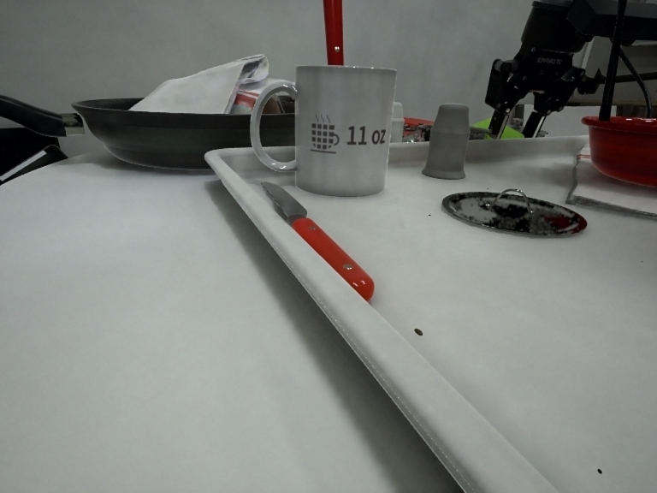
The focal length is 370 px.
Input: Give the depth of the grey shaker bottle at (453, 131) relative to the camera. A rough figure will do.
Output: About 36 centimeters.
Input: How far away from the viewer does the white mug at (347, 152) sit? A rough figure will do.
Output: About 29 centimeters.
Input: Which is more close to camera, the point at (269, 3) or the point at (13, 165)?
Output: The point at (13, 165).
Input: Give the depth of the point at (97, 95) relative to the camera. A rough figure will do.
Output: About 66 centimeters.
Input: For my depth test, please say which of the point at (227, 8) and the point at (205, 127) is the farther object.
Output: The point at (227, 8).
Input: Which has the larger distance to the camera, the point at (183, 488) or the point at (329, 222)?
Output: The point at (329, 222).
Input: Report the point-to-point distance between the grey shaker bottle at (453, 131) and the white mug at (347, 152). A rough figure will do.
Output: About 13 centimeters.
